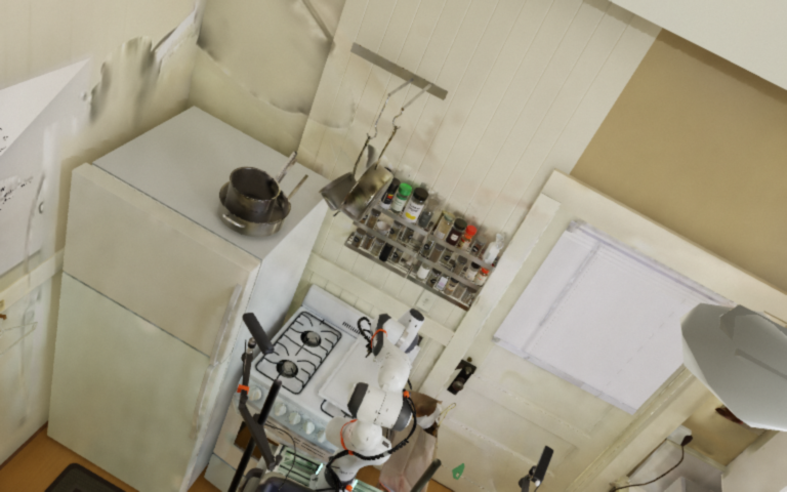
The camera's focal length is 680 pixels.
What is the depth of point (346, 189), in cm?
263.2
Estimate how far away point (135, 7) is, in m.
2.343
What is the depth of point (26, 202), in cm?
233.6
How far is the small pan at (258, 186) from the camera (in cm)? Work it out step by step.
Actual size ≈ 18.1 cm
Edges: (233, 170), (280, 190)
Size in the image = √((280 - 233)² + (190 - 170)²) = 51 px
Depth = focal length · actual size / size in the image = 680 · 18.1 / 51 = 241.3 cm
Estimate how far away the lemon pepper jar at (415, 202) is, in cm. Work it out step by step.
Actual size ≈ 15.3 cm
Edges: (407, 221), (423, 188)
Size in the image = √((423 - 407)² + (221 - 188)²) = 37 px
Depth = focal length · actual size / size in the image = 680 · 15.3 / 37 = 281.2 cm
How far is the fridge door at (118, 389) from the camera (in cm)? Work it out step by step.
Actual size ≈ 75.1 cm
Edges: (54, 357), (203, 432)
Size in the image = √((203 - 54)² + (432 - 357)²) = 167 px
Depth = focal length · actual size / size in the image = 680 · 75.1 / 167 = 305.8 cm
